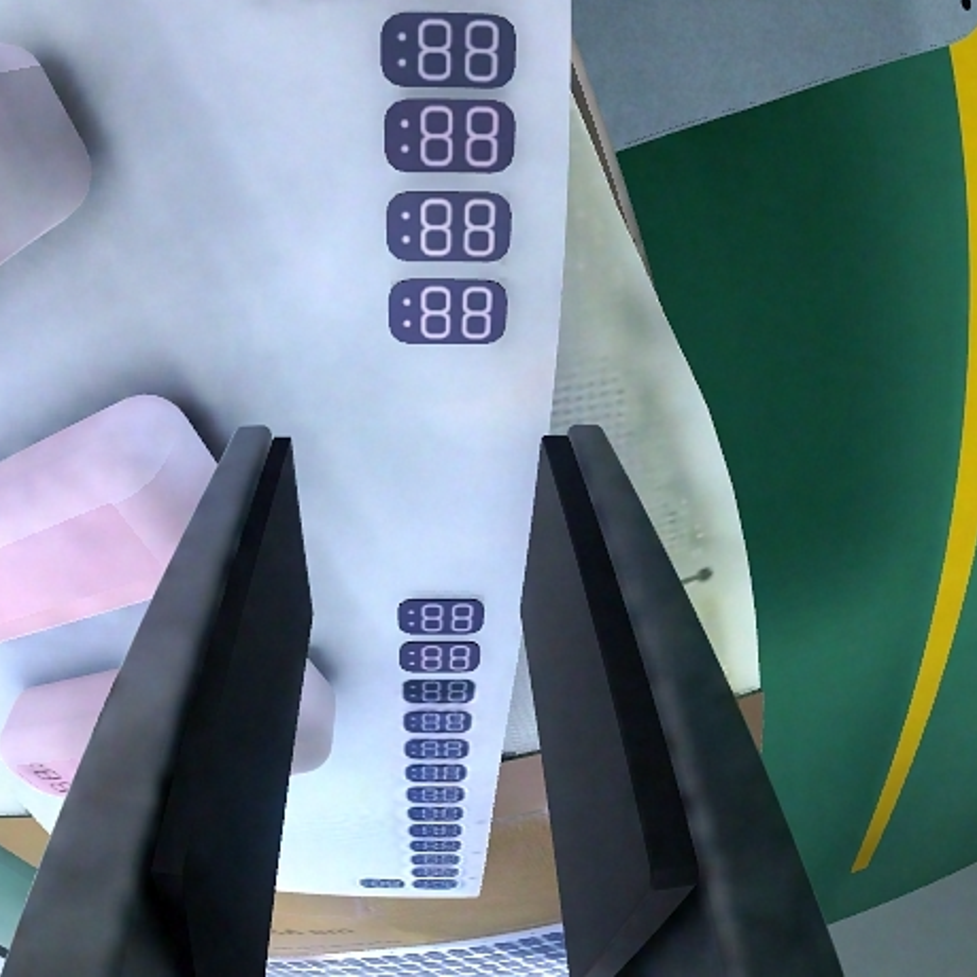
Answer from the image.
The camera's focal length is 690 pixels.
The along-axis distance from the fingertips to the display sticker near (449,323) works out to 1.3 inches.
In the pointing direction, the distance still to close between the jaws and the label near (421,60) is 1.2 inches.
Only counting the approach direction, the spot at pixel (347,865) is forward of the fingertip plane by 1.6 inches.
The spot at pixel (423,738) sits 6.7 inches from the camera.
Measured sideways from the fingers, the position of the display sticker near (449,323) is 0.2 inches to the right.
To line up with the spot at pixel (347,865), the gripper must shift left.
